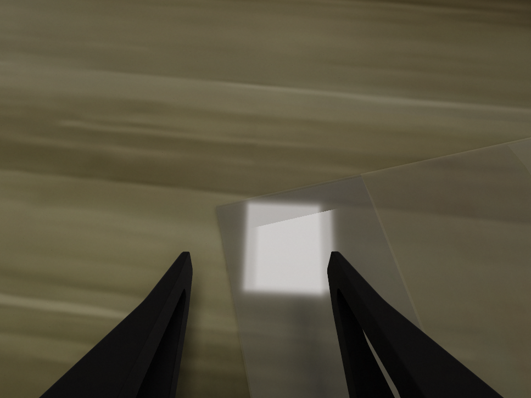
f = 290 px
If you want to line up with pixel (x=51, y=203), is it a left or a right move? Return JSON. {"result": "left"}
how much do we shift the wrist sideways to center the fingers on pixel (x=7, y=253)
[inches] Return JSON. Count left as positive. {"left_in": 6.1}
how much further forward from the jaw tips to pixel (x=51, y=203)
[inches] Return JSON. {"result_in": 2.4}
State the lateral offset of pixel (x=498, y=80) with respect to the gripper tips. [inches] Return JSON. Positive means left. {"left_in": -7.4}
What's the remaining forward stroke to pixel (x=498, y=80)? [inches] Return JSON. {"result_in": 5.7}
